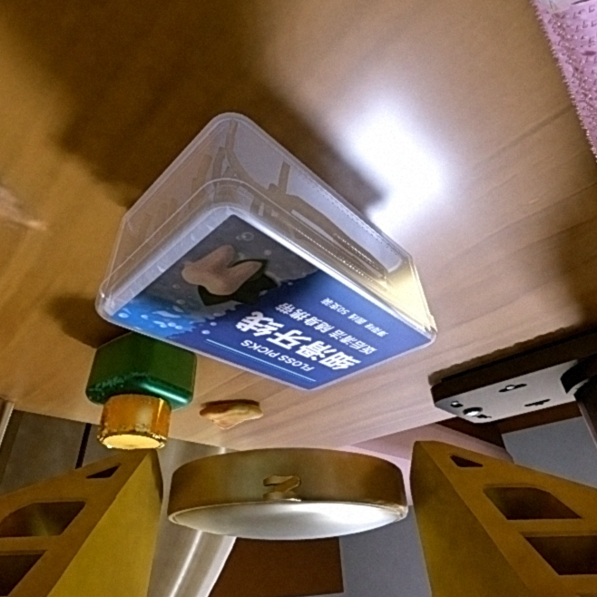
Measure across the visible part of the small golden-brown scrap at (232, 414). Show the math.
Real size ≈ 3.6 cm
Endpoints: (208, 419), (262, 410)
Size in the image = sqrt((262 - 208)^2 + (419 - 410)^2) = 55 px
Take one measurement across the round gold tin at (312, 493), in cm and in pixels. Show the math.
Real size ≈ 4.9 cm
Endpoints: (169, 493), (405, 493)
Size in the image = 405 - 169 = 236 px
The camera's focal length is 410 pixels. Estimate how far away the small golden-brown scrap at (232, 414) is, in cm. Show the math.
Distance from the camera = focal length * real size / size in the image = 410 * 3.6 / 55 = 26.8 cm
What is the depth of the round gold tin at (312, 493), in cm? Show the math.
Distance from the camera = focal length * real size / size in the image = 410 * 4.9 / 236 = 8.5 cm
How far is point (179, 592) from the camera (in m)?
0.376
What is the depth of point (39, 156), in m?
0.110
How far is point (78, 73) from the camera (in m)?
0.092
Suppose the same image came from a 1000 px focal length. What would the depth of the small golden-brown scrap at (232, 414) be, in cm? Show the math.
Distance from the camera = focal length * real size / size in the image = 1000 * 3.6 / 55 = 65.5 cm
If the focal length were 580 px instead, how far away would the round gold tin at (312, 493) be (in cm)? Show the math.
Distance from the camera = focal length * real size / size in the image = 580 * 4.9 / 236 = 12.0 cm
